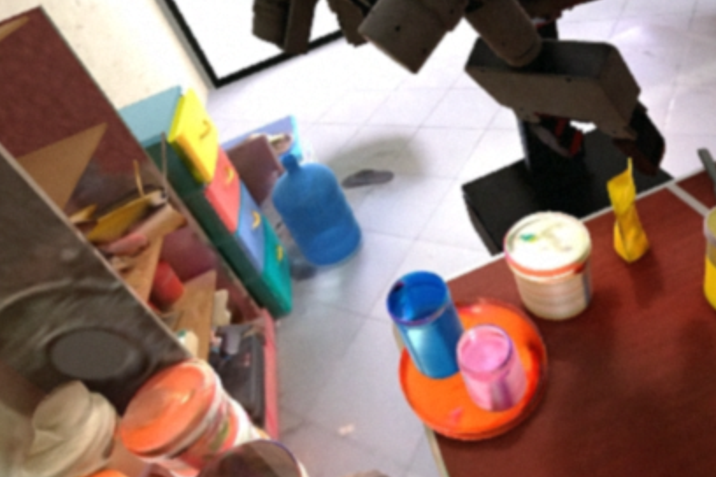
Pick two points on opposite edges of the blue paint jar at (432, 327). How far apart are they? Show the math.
True size ≈ 17.2 cm
Edge pixels: (406, 275), (455, 373)
Size in the image = √((455 − 406)² + (373 − 275)²) = 110 px
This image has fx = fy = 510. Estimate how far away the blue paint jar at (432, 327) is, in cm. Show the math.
Distance from the camera = focal length × true size ÷ size in the image = 510 × 17.2 ÷ 110 = 79.7 cm
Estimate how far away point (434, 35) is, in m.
0.43
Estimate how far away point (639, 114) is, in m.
0.62
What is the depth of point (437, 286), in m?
0.81
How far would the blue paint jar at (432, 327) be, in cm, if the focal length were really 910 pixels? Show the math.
Distance from the camera = focal length × true size ÷ size in the image = 910 × 17.2 ÷ 110 = 142.3 cm
